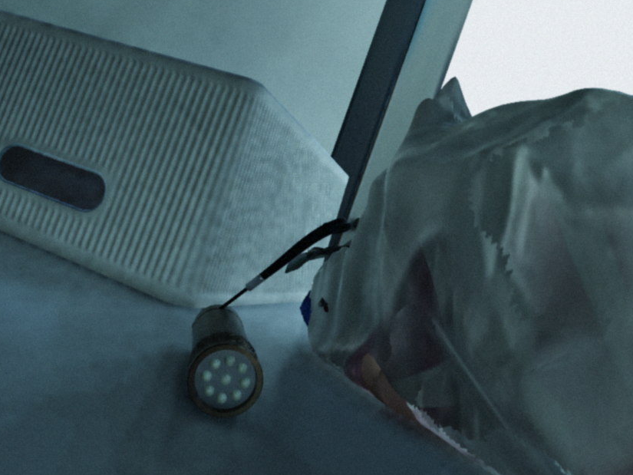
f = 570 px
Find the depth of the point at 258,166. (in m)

0.430

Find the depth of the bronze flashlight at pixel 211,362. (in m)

0.205

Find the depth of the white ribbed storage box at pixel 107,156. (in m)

0.405

